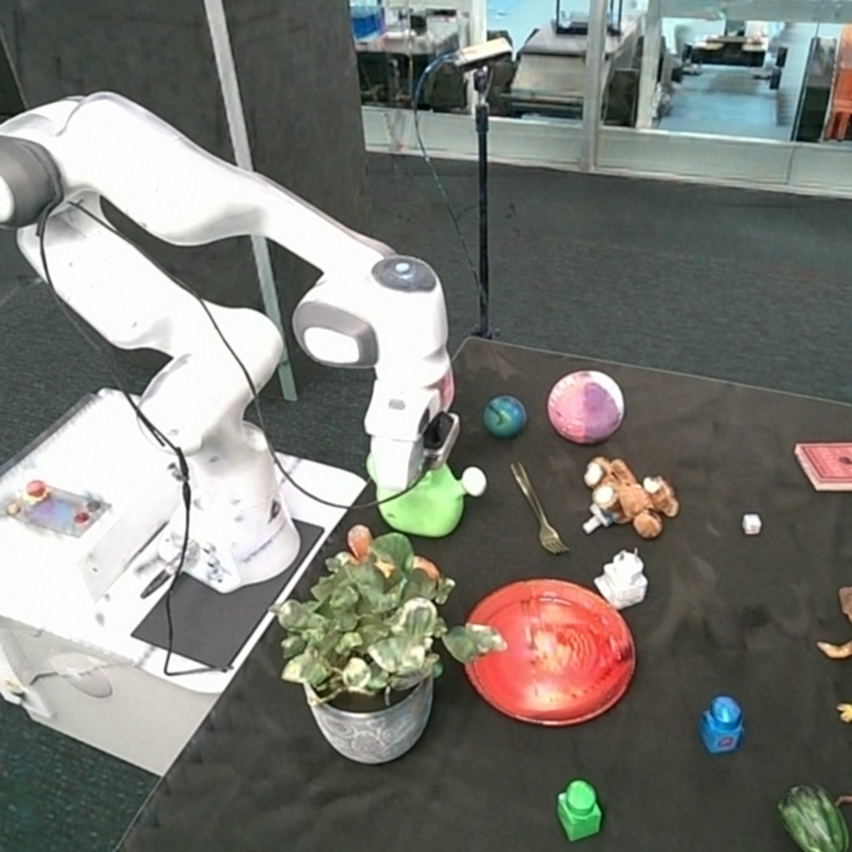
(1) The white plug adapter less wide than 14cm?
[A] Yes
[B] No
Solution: [A]
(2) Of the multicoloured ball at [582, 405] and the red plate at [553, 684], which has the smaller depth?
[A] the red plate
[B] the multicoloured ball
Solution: [A]
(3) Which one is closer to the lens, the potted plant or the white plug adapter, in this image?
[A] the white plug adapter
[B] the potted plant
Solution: [B]
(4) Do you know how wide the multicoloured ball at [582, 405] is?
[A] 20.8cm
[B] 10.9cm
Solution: [B]
